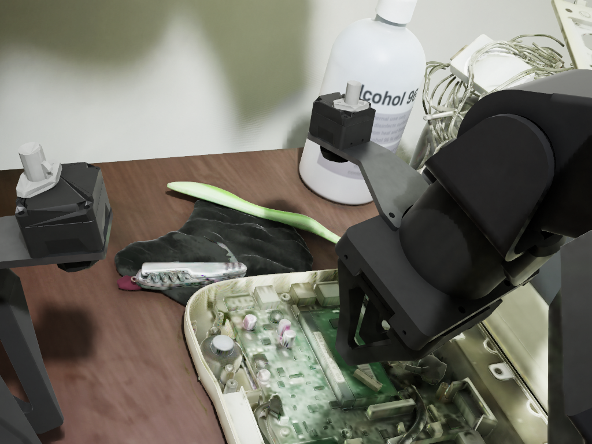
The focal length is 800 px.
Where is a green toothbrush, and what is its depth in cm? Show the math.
Position in the image: (303, 219)
Endpoints: (176, 182), (336, 234)
Apparent span = √((336 - 176)² + (234 - 182)²) = 168 px
Real span ≈ 12.4 cm
Distance from the camera = focal length × real span / apparent span = 800 × 12.4 / 168 = 59.0 cm
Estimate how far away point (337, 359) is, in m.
0.48
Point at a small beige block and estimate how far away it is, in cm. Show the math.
Position in the image: (367, 378)
Endpoints: (355, 371), (380, 389)
Apparent span = √((380 - 355)² + (389 - 371)²) = 31 px
Real span ≈ 1.8 cm
Distance from the camera = focal length × real span / apparent span = 800 × 1.8 / 31 = 46.5 cm
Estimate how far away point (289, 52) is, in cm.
75.9
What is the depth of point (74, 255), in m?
0.27
